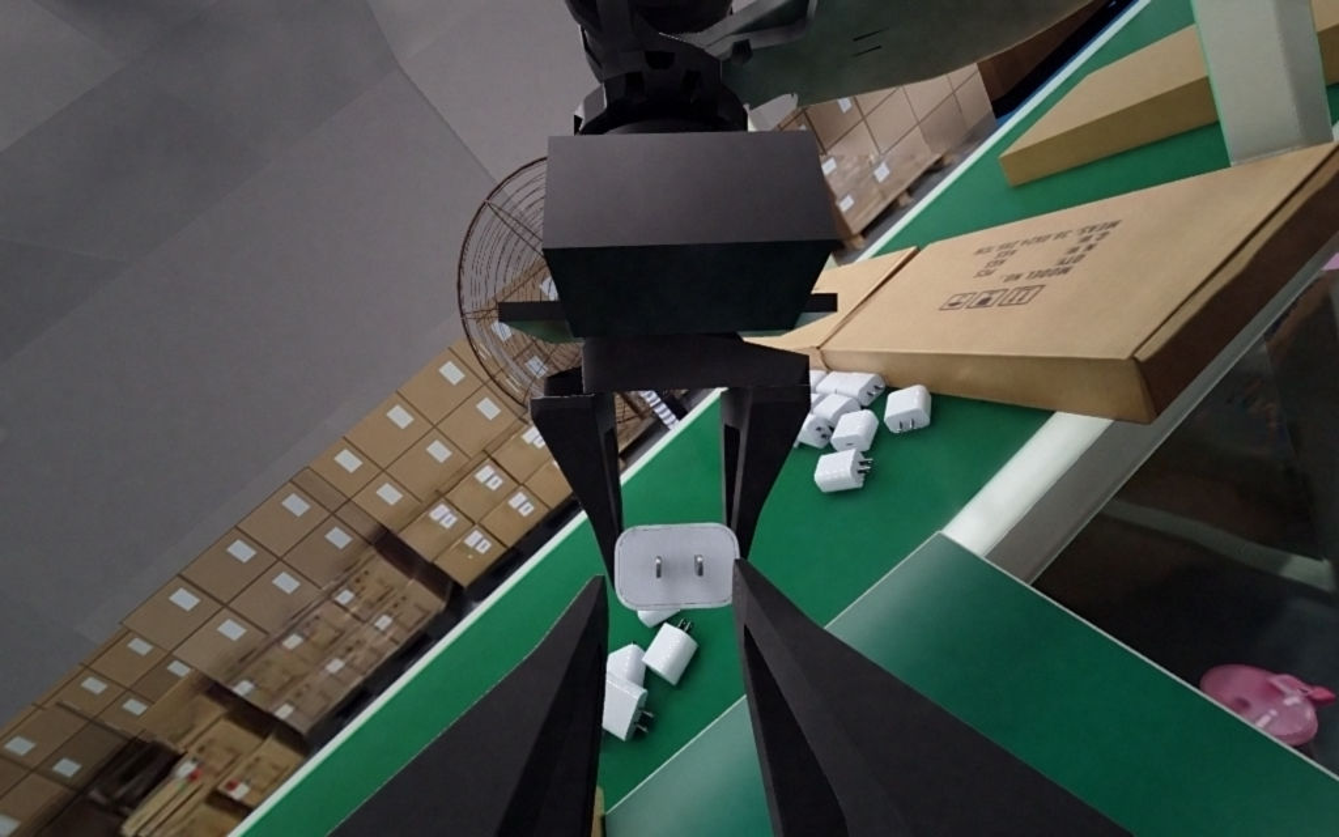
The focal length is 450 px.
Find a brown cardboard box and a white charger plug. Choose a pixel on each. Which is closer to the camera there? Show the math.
Brown cardboard box: pixel (1048, 340), depth ≈ 37.1 cm
White charger plug: pixel (663, 572), depth ≈ 14.9 cm
Compare the depths: 14.9 < 37.1
Closer to the camera: white charger plug
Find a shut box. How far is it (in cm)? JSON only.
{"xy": [1150, 92], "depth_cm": 60.1}
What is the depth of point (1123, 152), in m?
0.648
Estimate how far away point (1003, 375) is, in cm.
41.1
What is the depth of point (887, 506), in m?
0.436
